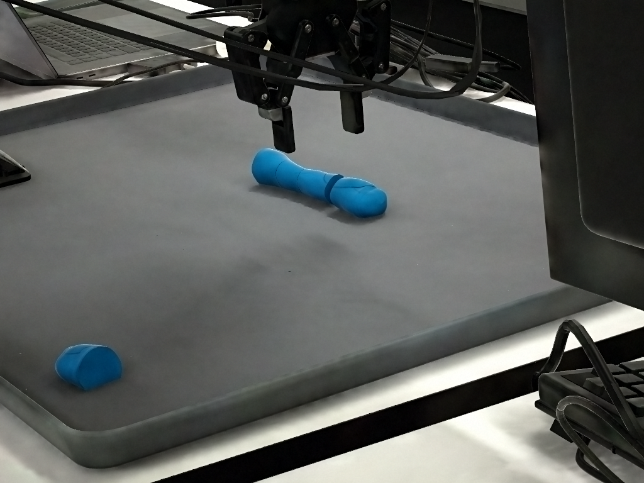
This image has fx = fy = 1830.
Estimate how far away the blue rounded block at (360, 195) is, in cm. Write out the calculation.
Real span ≈ 3.1 cm
Edge pixels: (351, 214), (367, 181)
Apparent span = sqrt((367 - 351)^2 + (214 - 181)^2) = 37 px
Depth = focal length * real span / apparent span = 1830 * 3.1 / 37 = 153.3 cm
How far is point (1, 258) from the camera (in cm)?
147.7
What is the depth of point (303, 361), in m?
1.211
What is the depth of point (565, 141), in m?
1.029
